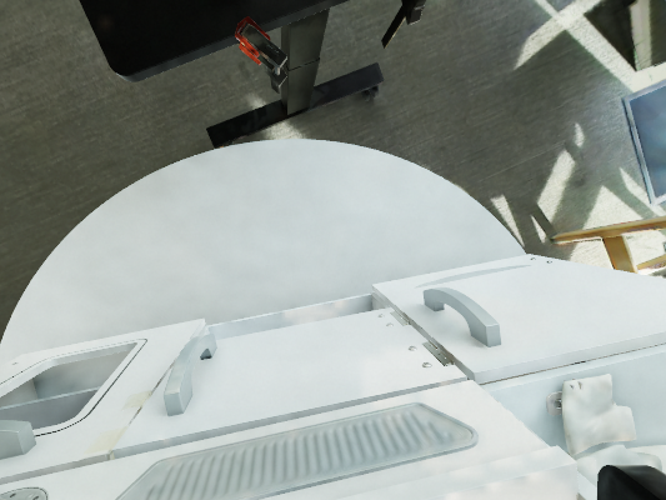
Along the camera's viewing axis, the chair at pixel column 619, row 258 is 131 cm out.
The distance from the camera to the surface at column 30, row 365 comes out to 43 cm.
The distance from the camera to the surface at column 254, row 129 is 116 cm.
